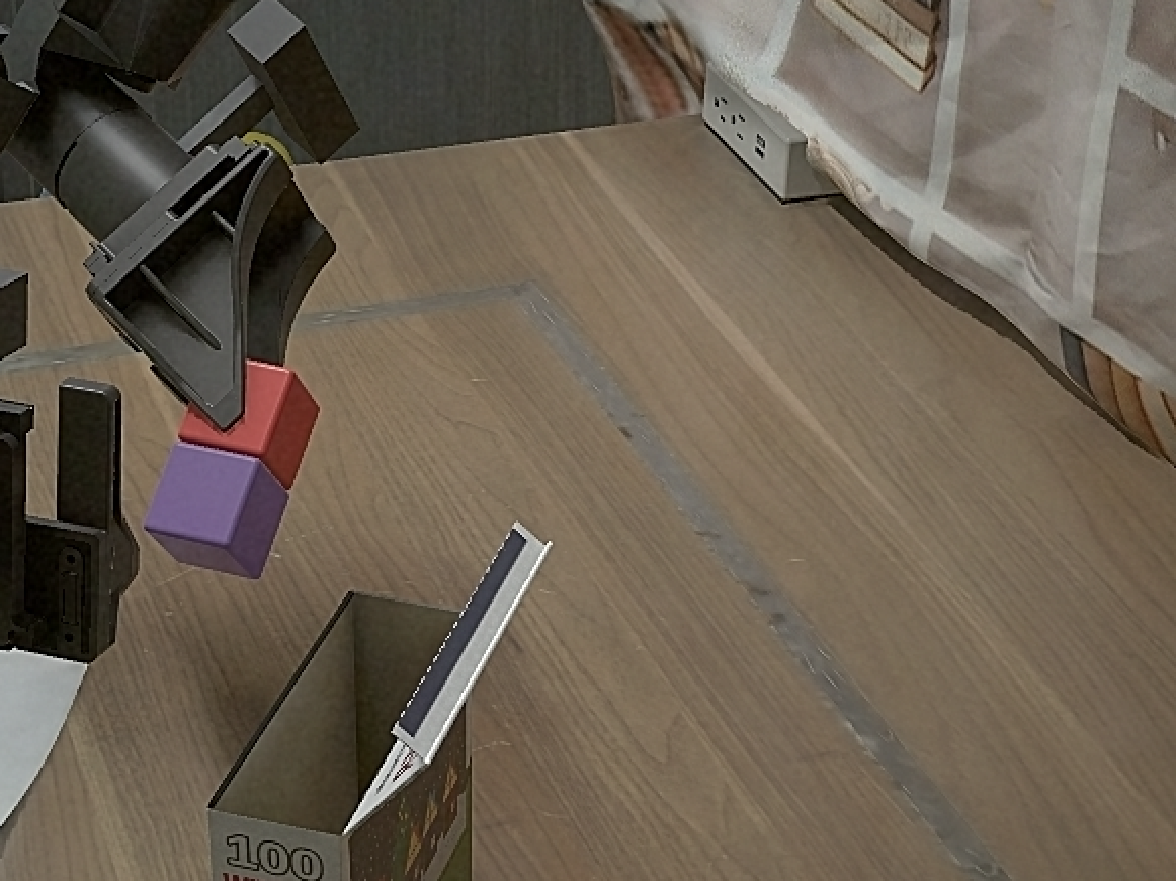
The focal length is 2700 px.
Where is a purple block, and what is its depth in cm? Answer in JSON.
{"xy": [235, 521], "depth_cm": 111.4}
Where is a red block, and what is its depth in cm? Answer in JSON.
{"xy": [272, 389], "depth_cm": 113.2}
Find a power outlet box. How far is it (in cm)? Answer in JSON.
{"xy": [737, 114], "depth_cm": 181.7}
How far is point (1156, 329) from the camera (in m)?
1.451
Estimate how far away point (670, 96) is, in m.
1.966
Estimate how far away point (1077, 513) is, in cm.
145.3
